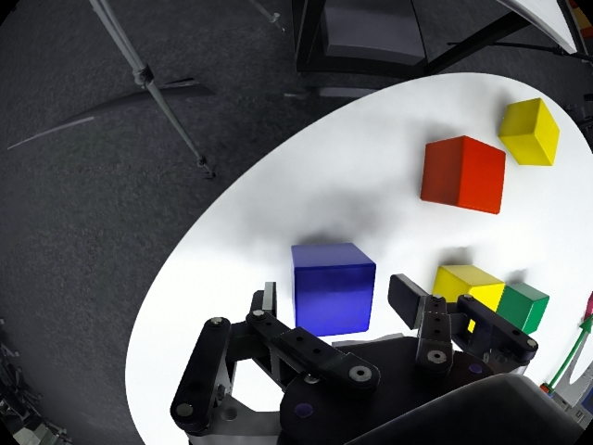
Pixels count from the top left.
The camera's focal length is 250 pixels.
Aligning the TCP with the point at 411,120 requires a shift to the right.
Getting the TCP in line with the point at 153,403 takes 20.2 centimeters left and 18.8 centimeters down.
Seen from the wrist camera, the point at 411,120 sits off the gripper axis vertically, at 12.3 centimeters up.
The separation between the fingertips and the point at 420,116 measures 15.4 centimeters.
The camera's distance to the point at 411,120 comes out to 17.4 centimeters.
Measured along the approach axis, the fingertips are short of the point at 153,403 by 2.6 centimeters.
